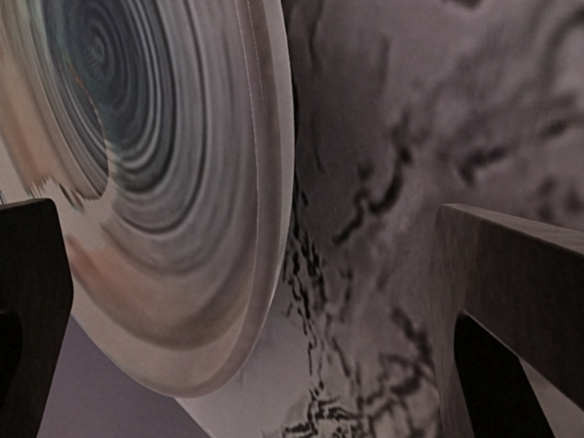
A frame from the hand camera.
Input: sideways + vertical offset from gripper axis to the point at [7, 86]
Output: The gripper should go 105 mm left and 26 mm down.
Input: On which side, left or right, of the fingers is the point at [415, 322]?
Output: From what I can see, right.
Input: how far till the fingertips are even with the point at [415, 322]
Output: Still 28 mm.
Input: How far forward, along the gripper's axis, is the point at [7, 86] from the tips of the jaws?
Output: 159 mm forward.
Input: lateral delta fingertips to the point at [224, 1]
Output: Best guess: 7 mm left.
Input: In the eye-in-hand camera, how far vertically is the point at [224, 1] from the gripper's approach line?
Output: 21 mm up in the wrist view.
